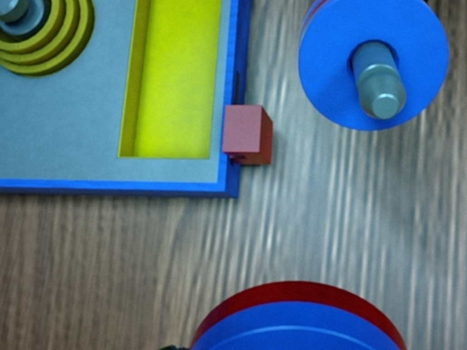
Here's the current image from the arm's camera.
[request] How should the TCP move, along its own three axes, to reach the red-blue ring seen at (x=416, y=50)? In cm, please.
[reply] 2.7 cm right / 4.5 cm up / 6.4 cm forward
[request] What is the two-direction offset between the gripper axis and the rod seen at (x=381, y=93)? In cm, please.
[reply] 1.6 cm right / 4.1 cm up
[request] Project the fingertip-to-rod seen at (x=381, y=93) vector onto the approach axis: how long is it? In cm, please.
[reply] 3.7 cm
